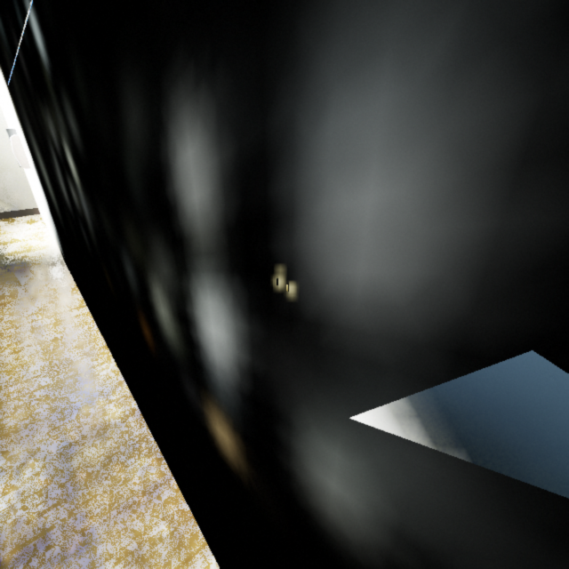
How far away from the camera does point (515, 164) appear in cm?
10.5

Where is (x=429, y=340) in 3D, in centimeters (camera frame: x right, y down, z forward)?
(7.2, 2.8, 15.1)

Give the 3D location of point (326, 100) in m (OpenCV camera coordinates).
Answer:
(0.022, -0.094, 0.155)

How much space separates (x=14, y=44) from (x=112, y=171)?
1.040 m

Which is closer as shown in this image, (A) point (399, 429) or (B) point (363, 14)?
(B) point (363, 14)

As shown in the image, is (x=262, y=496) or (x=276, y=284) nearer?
(x=276, y=284)

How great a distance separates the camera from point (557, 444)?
0.395 ft

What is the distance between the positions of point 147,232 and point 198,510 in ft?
3.067

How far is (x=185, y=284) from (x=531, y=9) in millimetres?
391

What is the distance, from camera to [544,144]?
0.320 feet

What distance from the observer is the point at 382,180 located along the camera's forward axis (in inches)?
5.69

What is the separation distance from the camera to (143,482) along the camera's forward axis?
1217 millimetres

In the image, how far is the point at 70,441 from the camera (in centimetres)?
137.5

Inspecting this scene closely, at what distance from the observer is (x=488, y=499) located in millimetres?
151

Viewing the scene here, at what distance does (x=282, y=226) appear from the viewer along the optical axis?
0.213 meters

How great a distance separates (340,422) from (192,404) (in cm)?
44.2

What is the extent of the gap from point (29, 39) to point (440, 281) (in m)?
1.163

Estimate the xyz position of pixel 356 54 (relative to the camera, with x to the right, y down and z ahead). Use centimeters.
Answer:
(3.2, -10.3, 13.6)

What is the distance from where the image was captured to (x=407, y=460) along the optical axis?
0.612 ft

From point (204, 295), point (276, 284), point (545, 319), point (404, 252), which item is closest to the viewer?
point (545, 319)

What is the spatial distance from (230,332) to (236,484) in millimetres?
333

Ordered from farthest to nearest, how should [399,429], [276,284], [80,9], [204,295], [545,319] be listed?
[80,9], [204,295], [276,284], [399,429], [545,319]

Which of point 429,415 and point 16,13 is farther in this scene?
point 16,13
